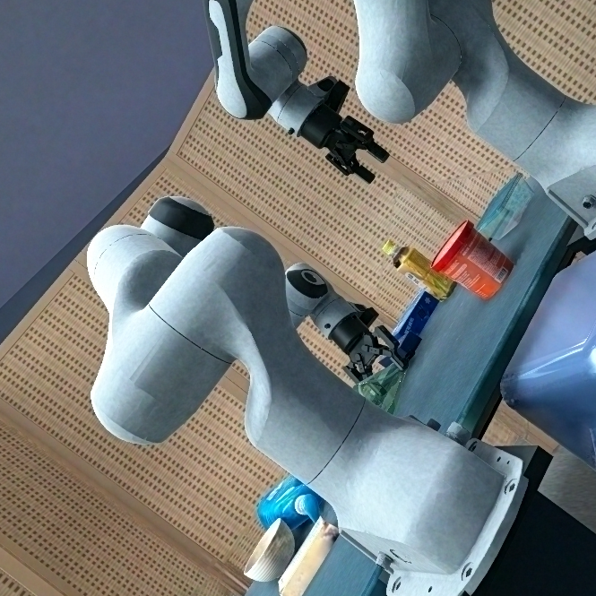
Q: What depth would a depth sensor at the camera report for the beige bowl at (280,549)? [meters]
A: 1.16 m
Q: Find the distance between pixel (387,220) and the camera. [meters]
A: 2.00 m
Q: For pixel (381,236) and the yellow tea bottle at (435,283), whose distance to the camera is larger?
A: pixel (381,236)
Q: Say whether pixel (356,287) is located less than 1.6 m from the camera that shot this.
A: nope
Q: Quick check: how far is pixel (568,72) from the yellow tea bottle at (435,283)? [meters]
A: 0.69 m
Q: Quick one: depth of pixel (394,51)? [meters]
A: 0.72 m
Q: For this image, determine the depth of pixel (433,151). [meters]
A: 1.81 m
